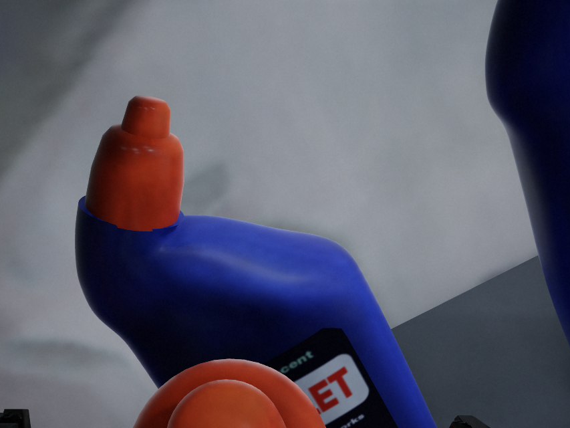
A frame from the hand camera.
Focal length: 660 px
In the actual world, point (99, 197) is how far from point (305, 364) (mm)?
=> 94mm
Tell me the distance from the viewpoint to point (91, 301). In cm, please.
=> 22.6cm
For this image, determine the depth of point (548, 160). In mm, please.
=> 224mm
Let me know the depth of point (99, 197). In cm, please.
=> 20.9cm
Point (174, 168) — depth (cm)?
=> 21.2cm
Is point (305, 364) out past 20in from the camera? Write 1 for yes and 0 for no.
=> 0
